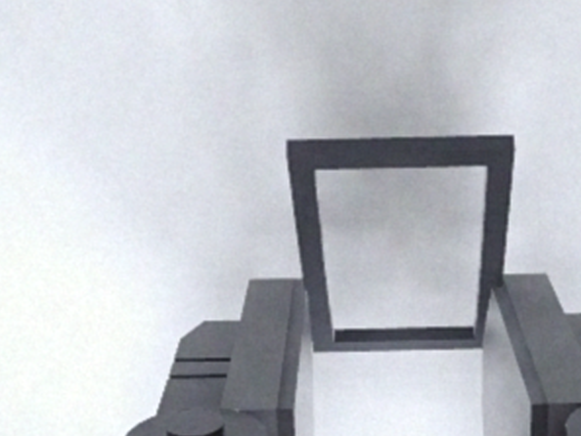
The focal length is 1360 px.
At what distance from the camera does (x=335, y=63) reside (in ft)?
0.554

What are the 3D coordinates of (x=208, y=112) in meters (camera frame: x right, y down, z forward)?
(-0.010, -0.013, 0.170)

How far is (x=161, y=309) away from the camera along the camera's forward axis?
175mm

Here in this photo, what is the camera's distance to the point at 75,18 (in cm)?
16.9

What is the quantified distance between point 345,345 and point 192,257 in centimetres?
2.6

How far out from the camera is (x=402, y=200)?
171mm

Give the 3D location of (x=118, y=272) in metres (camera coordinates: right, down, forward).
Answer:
(-0.022, 0.007, 0.174)

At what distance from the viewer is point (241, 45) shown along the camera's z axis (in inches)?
6.65

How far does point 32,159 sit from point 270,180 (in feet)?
0.098

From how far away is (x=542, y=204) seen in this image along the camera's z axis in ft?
0.561

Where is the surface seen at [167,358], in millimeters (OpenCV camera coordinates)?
(-16, 18, 176)

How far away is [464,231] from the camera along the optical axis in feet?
0.564

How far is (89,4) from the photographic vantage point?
169mm

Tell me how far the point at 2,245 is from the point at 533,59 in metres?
0.071

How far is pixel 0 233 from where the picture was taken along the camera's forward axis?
0.569 feet
